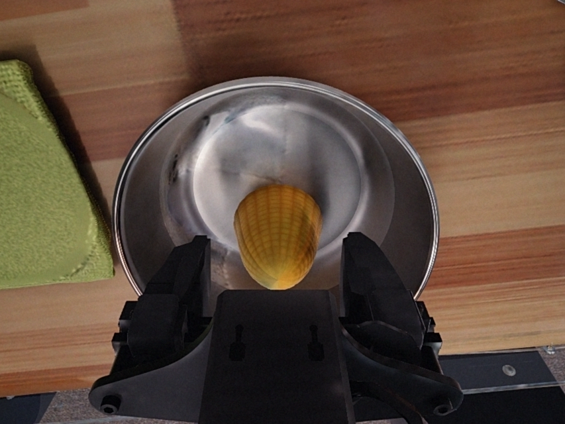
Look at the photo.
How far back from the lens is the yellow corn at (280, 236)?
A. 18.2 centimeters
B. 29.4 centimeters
A.
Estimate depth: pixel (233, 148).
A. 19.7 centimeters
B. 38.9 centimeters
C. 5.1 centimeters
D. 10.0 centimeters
A.
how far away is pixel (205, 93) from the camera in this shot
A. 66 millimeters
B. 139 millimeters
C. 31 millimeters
B.
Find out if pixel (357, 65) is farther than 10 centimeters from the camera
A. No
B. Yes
B.
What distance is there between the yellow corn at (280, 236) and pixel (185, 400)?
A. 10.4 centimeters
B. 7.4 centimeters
B.
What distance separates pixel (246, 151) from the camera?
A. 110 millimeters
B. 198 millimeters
B.
